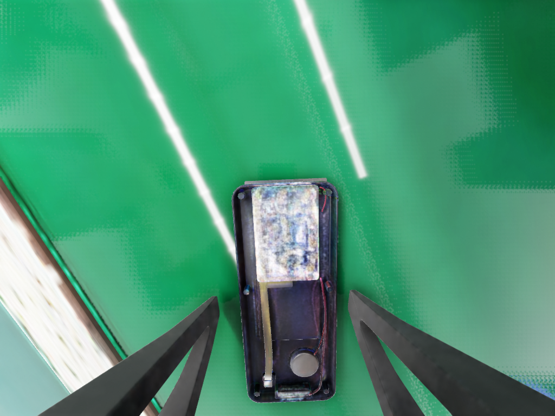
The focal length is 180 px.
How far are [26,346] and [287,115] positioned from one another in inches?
8.44

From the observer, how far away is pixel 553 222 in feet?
0.34

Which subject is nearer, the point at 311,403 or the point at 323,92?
the point at 323,92

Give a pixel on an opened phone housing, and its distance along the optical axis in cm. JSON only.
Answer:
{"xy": [299, 267], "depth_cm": 9.8}

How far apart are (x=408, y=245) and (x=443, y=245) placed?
0.067 feet

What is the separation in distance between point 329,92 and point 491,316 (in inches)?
6.75

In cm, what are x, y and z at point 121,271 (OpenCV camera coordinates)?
(-9.5, 3.8, 10.8)

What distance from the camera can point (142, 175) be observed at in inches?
3.89

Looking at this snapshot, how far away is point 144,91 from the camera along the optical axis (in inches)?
3.63

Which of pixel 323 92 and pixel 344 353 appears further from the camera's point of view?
pixel 344 353

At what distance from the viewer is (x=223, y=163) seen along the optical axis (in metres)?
0.10

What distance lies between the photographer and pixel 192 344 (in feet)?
0.24

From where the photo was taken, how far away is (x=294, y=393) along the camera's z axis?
11.0cm

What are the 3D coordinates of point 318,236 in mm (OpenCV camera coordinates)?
(22, 16, 95)

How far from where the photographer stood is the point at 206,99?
93 mm

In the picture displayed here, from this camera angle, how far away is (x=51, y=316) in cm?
10.7

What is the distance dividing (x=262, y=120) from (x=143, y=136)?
0.07 meters

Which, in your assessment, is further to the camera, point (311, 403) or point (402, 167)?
point (311, 403)
